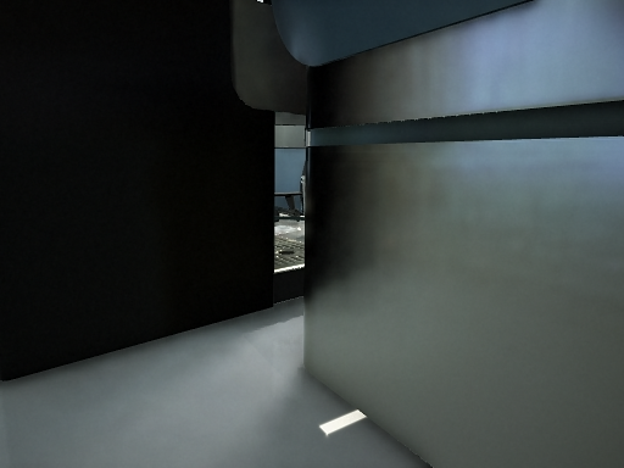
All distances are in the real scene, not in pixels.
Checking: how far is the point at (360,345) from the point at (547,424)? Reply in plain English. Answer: Straight-line distance, the point at (360,345) to the point at (547,424): 4.0 in.
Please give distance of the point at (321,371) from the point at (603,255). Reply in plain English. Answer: Straight-line distance, the point at (321,371) to the point at (603,255): 7.3 in.
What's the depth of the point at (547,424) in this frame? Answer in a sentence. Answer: The point at (547,424) is at a depth of 5.7 in.
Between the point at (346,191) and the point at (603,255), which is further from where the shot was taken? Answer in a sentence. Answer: Looking at the point at (603,255) and the point at (346,191), the one further back is the point at (346,191).
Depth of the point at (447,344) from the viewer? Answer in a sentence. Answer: The z-distance from the camera to the point at (447,344) is 6.9 in.
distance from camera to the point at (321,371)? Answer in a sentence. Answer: From the look of it, the point at (321,371) is 10.3 in from the camera.
